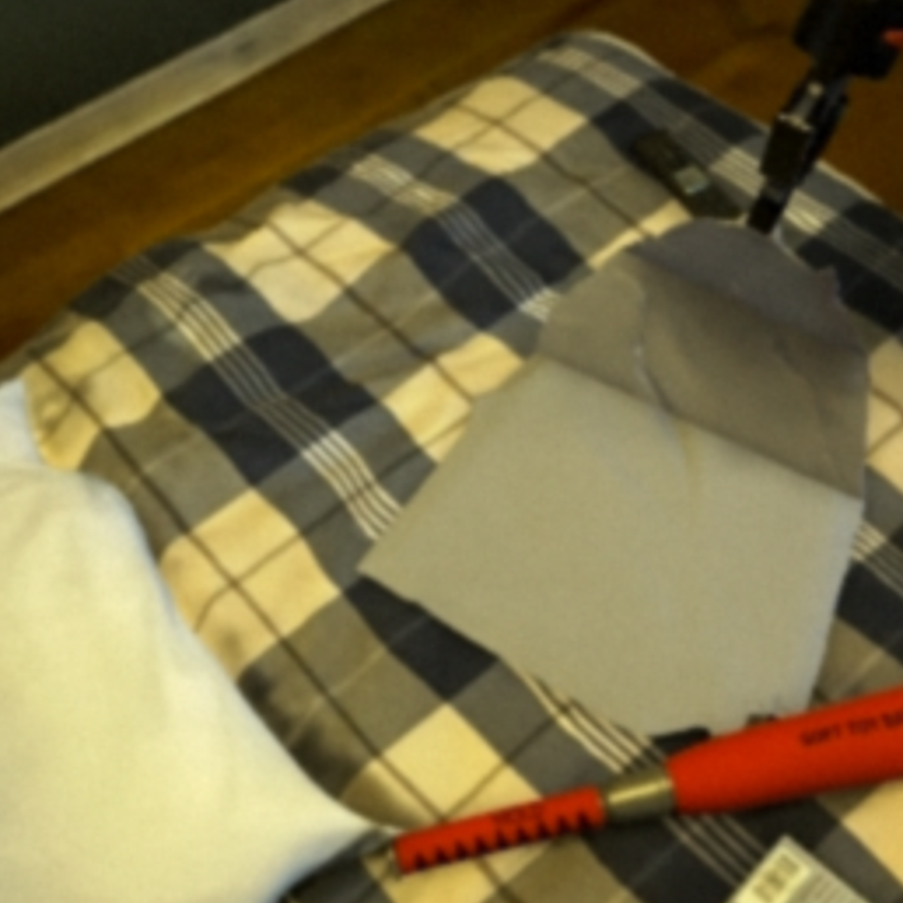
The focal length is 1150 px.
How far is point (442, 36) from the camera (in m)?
2.55
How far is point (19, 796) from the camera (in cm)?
83.2
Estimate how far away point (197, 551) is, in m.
1.09
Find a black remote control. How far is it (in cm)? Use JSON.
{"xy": [649, 148], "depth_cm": 135.3}
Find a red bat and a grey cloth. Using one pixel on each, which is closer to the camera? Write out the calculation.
Red bat: at (691, 782), depth ≈ 92.8 cm
Grey cloth: at (708, 418), depth ≈ 113.9 cm
Depths: 92.8 < 113.9
Closer: red bat
